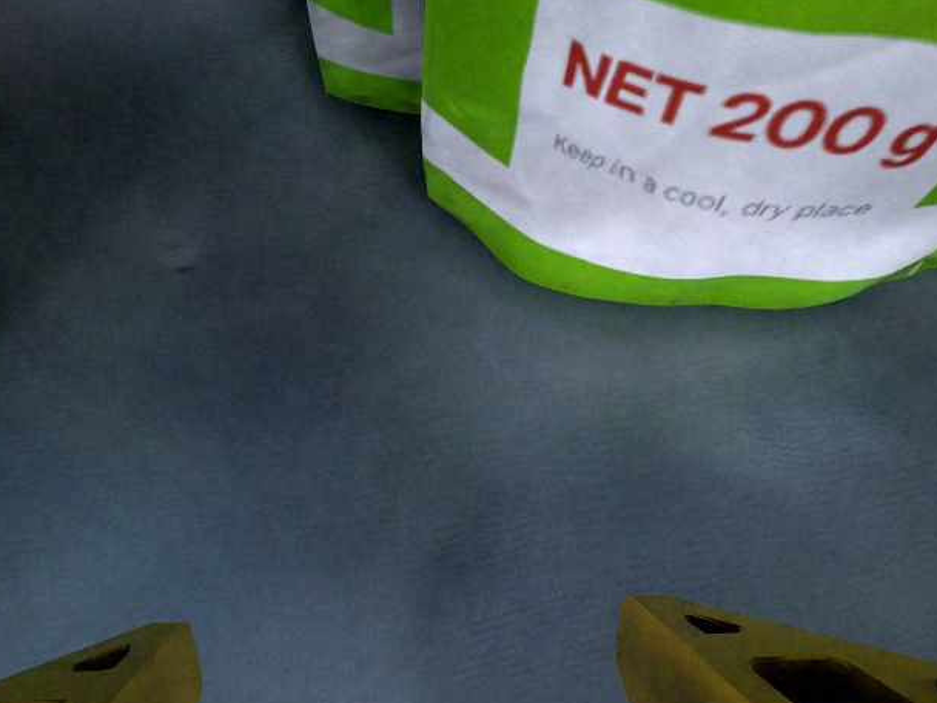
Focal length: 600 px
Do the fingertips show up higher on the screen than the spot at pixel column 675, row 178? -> no
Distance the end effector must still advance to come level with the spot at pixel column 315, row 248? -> ~129 millimetres
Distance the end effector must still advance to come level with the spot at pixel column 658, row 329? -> ~101 millimetres
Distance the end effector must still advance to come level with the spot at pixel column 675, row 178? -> ~78 millimetres
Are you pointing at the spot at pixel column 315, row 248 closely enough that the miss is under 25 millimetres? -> no
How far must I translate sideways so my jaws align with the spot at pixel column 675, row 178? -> right 66 millimetres
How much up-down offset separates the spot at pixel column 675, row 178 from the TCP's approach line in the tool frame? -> up 59 millimetres
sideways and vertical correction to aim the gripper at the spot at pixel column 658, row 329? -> right 80 millimetres; up 13 millimetres
